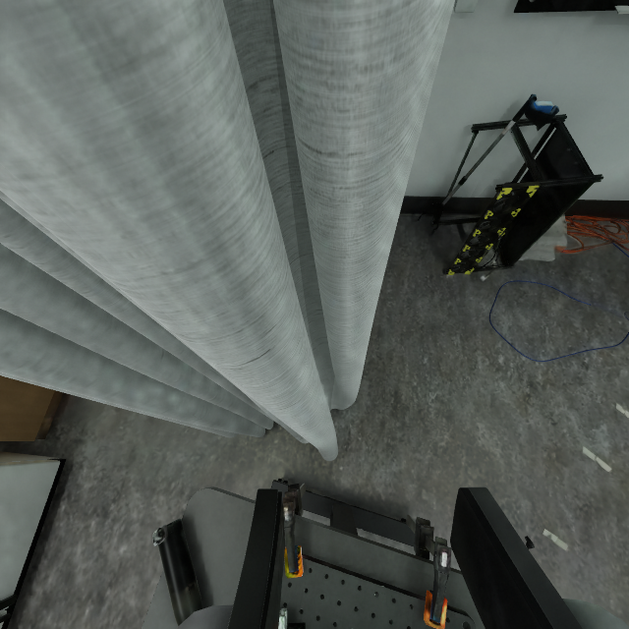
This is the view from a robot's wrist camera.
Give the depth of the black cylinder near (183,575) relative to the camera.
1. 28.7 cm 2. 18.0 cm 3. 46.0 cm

3.

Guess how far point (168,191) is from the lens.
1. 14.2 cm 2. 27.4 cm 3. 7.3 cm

3.

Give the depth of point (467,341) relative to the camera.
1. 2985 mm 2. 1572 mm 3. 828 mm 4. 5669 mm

2.

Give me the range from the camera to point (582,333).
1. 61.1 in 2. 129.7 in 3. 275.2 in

1.

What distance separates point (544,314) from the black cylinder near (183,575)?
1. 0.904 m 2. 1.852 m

2.

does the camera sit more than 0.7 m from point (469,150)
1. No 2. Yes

2.

